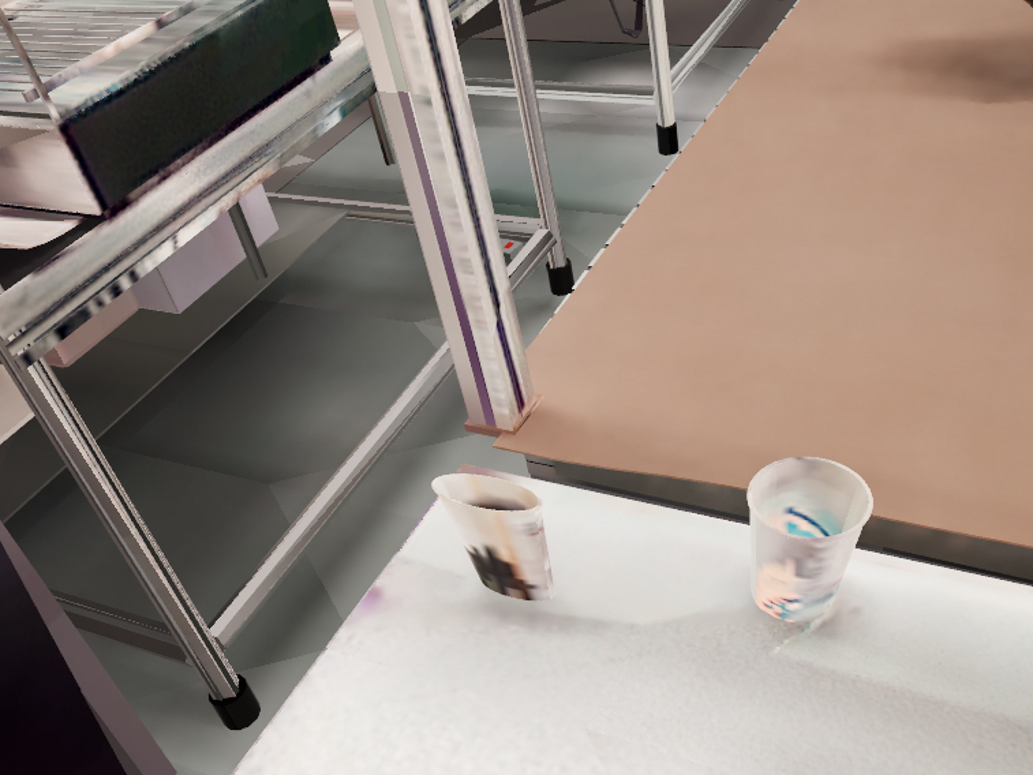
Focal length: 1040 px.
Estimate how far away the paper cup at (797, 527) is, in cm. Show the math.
Actual size ≈ 10.5 cm
Edges: (762, 609), (827, 460)
Size in the image = √((827 - 762)² + (609 - 460)²) = 163 px
Distance = focal length × actual size / size in the image = 1040 × 10.5 / 163 = 67.0 cm
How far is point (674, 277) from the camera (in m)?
0.950
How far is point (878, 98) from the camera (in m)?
1.186
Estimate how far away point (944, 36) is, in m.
1.301
